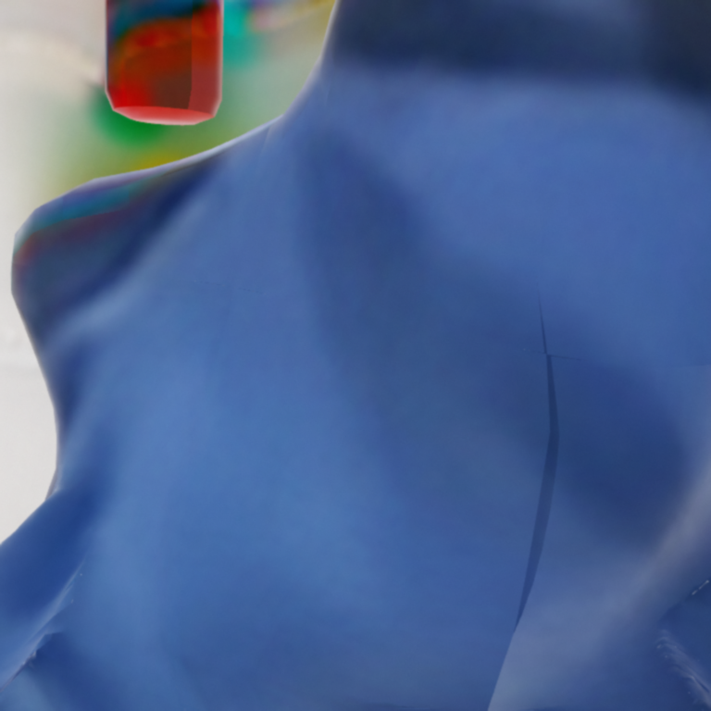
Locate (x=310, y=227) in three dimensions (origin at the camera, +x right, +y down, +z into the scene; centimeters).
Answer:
(-0.5, -1.4, 7.8)

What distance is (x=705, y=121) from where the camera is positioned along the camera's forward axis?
2.48 inches

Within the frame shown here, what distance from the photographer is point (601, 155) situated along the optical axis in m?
0.06

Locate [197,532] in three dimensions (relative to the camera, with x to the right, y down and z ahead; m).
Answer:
(-0.017, 0.019, 0.075)

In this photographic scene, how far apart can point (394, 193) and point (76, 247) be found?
0.131 ft

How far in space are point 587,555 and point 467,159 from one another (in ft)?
0.12

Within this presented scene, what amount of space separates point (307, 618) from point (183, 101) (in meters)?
0.08

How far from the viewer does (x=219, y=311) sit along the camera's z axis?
82mm

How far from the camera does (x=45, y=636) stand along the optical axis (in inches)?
3.07

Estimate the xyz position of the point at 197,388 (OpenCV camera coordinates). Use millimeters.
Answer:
(-18, 4, 79)

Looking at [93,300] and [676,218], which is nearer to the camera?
[676,218]

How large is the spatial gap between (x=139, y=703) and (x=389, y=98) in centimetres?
6.9

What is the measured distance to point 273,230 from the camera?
8.1 cm

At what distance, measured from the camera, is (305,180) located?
0.08m

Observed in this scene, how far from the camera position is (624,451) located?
0.194ft

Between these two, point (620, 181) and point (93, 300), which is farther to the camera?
point (93, 300)

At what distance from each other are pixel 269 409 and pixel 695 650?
0.05 m

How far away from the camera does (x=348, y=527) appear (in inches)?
2.64

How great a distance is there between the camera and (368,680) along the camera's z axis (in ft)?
0.24

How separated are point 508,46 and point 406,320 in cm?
2.8
